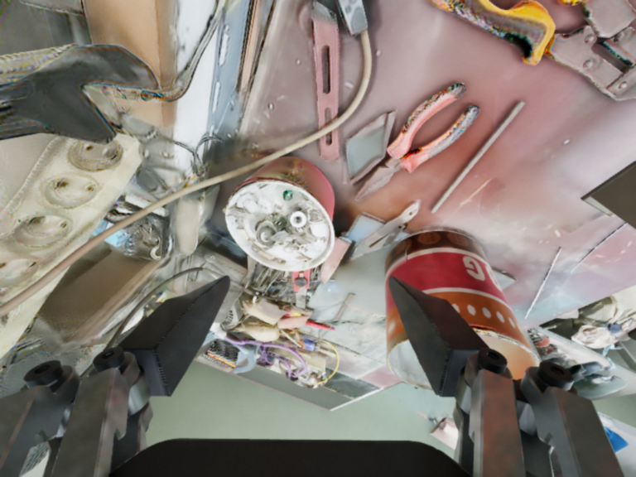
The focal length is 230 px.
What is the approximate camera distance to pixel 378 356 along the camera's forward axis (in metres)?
0.60

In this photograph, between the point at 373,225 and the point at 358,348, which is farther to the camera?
the point at 358,348

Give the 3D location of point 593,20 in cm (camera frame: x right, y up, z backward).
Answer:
(21.6, 17.1, -18.4)

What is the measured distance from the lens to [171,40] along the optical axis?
171 mm

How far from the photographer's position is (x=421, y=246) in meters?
0.32

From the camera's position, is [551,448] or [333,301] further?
[333,301]

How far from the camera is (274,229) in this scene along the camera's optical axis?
284 mm

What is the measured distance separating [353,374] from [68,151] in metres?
0.76

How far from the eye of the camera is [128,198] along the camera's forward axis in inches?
11.05

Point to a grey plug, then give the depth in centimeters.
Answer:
[355, 15], 20.7 centimeters

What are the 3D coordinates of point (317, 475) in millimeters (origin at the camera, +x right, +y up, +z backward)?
(0, -42, -41)

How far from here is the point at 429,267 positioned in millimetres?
288

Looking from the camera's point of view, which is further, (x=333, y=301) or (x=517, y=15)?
(x=333, y=301)

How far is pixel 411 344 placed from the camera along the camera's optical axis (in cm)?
9.8

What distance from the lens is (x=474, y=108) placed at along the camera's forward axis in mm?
234

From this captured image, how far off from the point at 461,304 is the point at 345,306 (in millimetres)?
276

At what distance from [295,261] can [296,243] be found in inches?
1.37

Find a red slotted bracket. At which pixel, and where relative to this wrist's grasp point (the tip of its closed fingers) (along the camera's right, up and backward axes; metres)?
(325, 20), offset (0.012, 0.225, -0.084)

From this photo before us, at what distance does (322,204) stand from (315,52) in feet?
0.50
